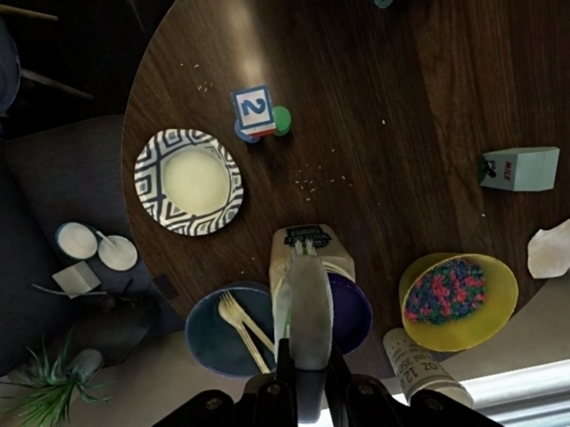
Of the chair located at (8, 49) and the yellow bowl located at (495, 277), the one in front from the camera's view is the yellow bowl.
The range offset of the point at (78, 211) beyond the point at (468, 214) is 62.3 centimetres.
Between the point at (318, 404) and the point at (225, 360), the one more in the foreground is the point at (318, 404).
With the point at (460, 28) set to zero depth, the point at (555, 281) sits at 71.3 centimetres.
